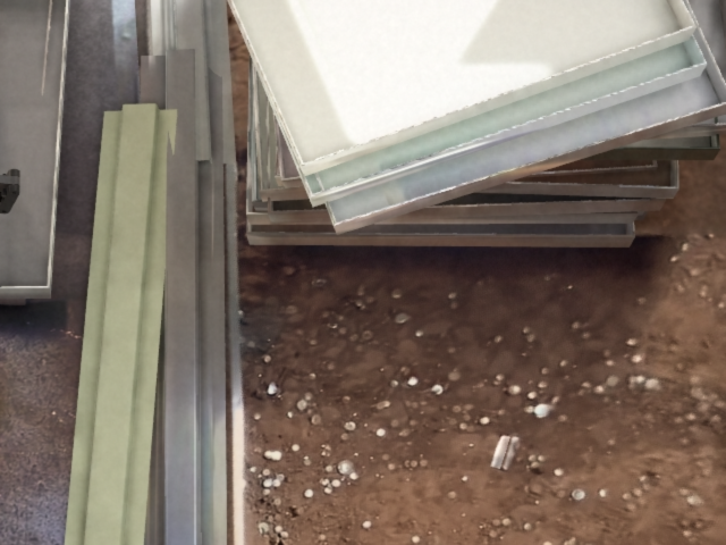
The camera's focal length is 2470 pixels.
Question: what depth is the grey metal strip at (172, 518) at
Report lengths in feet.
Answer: 8.2

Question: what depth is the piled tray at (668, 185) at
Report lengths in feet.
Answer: 8.2

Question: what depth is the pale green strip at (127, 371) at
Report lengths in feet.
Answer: 8.4

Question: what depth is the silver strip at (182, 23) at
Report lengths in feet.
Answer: 9.1

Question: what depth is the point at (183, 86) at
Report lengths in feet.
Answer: 8.9

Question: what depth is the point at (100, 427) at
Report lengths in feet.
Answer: 8.4

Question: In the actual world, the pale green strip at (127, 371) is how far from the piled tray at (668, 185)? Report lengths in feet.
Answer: 1.9

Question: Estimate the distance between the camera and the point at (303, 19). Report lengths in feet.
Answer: 7.8

